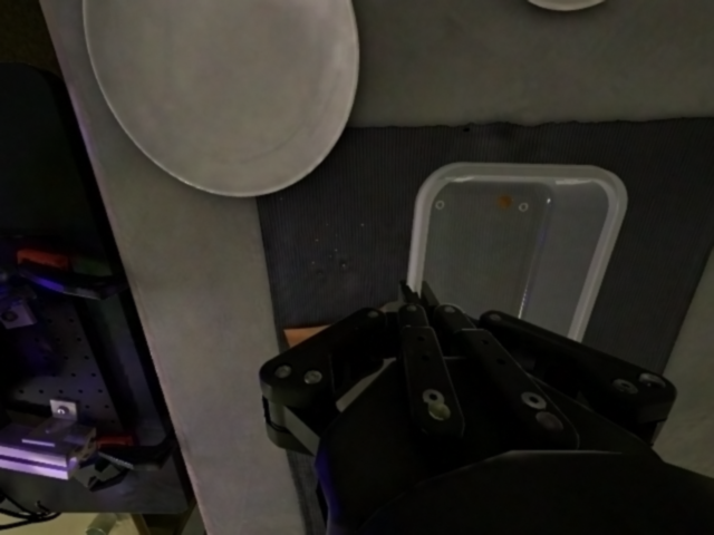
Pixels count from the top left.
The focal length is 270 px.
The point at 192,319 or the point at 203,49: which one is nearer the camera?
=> the point at 203,49
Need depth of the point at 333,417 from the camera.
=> 7.8 centimetres
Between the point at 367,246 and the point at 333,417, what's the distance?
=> 19.8 centimetres
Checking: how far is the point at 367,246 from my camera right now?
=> 26.4 centimetres
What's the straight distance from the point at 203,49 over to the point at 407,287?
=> 23.8 centimetres
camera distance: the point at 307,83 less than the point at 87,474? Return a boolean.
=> true
